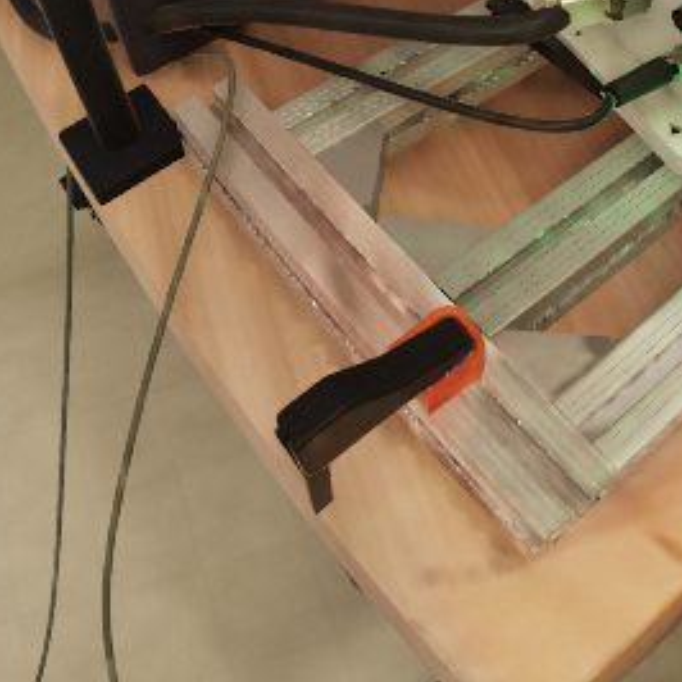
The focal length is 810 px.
farther from viewpoint the thick black cord located at (324, 21) vs the thin black cord located at (606, 108): the thick black cord
point (624, 593) depth from viewpoint: 295 millimeters
point (598, 596) range from camera: 296 millimeters
extra camera distance point (44, 65) compared to point (578, 257): 150 millimeters
point (503, 414) vs point (298, 306) closest: point (503, 414)
the thin black cord located at (606, 108)–point (598, 596) distance: 202 millimeters
